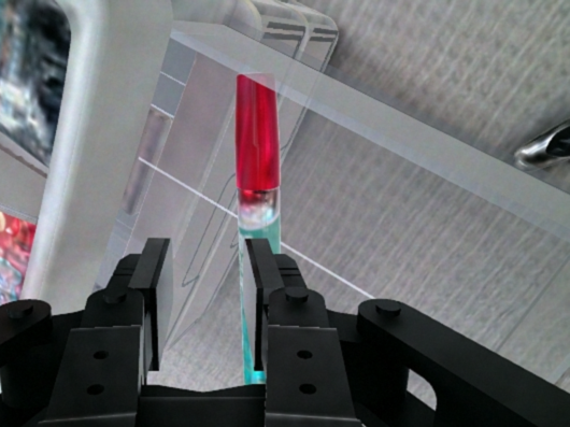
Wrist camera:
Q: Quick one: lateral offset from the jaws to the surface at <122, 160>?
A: 0.024 metres to the left, roughly.
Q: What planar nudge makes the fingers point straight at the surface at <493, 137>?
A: The offset is 0.147 metres to the right and 0.019 metres up.
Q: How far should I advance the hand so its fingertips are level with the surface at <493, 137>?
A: 0.133 metres or so.
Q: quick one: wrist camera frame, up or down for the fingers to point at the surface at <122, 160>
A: Camera frame says up.
